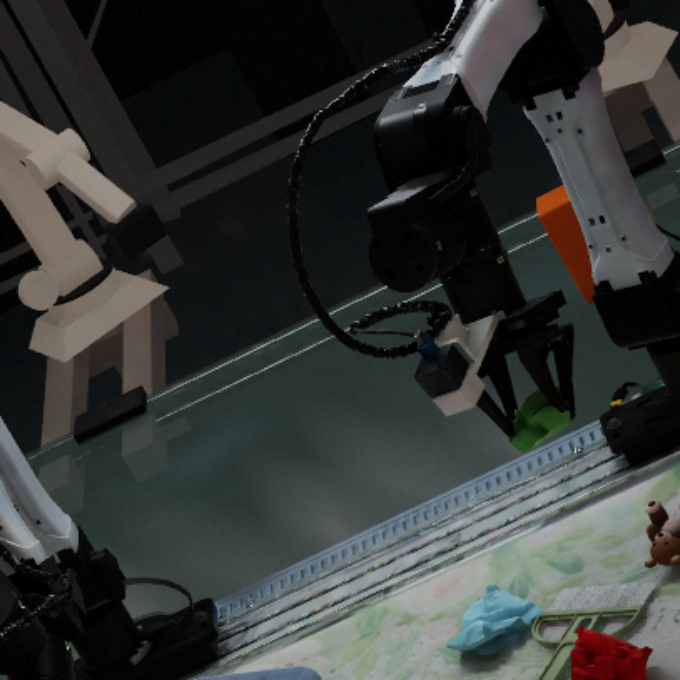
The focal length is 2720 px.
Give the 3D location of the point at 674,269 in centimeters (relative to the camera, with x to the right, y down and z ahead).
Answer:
(30.1, -6.3, 246.0)

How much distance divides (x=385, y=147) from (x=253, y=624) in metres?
0.614

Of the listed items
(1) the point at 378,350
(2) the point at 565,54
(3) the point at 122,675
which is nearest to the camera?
(1) the point at 378,350

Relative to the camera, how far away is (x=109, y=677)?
257.2cm

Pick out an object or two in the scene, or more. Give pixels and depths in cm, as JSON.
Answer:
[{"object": "light green hand brush", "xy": [573, 612], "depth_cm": 232.9}, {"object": "red paper scrap", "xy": [617, 670], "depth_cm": 216.7}, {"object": "green paper scrap", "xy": [547, 421], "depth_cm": 218.0}]

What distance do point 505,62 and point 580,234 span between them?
553 mm

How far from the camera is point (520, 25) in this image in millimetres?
2312

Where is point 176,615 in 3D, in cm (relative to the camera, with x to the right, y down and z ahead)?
(-15.8, 26.6, 262.1)

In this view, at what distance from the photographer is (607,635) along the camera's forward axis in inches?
86.67

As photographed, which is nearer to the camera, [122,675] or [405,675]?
[405,675]

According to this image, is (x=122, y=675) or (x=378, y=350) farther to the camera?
(x=122, y=675)

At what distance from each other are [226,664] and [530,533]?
1.039 feet

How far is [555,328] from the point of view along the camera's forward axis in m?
2.187

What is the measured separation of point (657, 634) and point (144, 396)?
1.063 meters

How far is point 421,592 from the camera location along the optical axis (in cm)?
249.8

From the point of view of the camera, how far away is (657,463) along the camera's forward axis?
8.239ft

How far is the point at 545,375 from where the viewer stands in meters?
2.172

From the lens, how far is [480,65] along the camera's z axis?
2.243 metres
